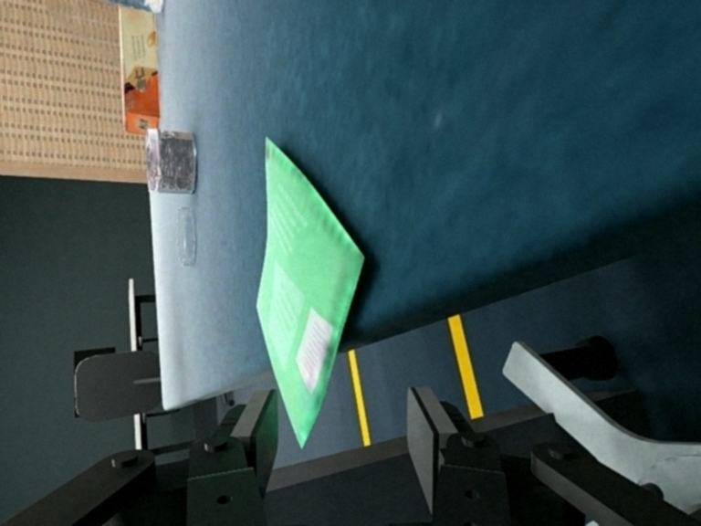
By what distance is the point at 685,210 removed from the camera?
6.4 cm

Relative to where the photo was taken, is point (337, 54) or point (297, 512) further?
point (297, 512)

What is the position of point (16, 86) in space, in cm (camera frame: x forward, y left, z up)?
(106.3, 78.9, 41.8)

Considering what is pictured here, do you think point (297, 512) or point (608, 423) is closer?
point (297, 512)

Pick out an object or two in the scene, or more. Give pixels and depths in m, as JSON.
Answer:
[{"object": "clear round jar lid", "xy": [186, 233], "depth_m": 0.437}, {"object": "green flat sachet", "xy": [315, 290], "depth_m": 0.156}, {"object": "clear paper clip jar", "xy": [179, 146], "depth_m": 0.403}]

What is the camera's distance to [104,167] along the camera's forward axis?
1.14m

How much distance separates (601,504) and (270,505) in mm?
474

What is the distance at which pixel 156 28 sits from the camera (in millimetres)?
736

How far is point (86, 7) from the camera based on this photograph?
1.14 metres

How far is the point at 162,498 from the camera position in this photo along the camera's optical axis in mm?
96

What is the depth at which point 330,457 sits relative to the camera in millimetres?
638

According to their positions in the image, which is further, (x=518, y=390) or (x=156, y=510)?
(x=518, y=390)

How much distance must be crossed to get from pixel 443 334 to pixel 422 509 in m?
0.75

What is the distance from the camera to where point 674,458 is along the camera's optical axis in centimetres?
53.4

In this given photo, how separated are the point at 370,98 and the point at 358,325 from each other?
7.0cm

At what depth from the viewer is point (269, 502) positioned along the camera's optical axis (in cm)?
48.5

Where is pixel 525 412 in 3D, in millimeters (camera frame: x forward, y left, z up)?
(756, -294, -251)

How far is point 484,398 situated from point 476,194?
1.15 meters
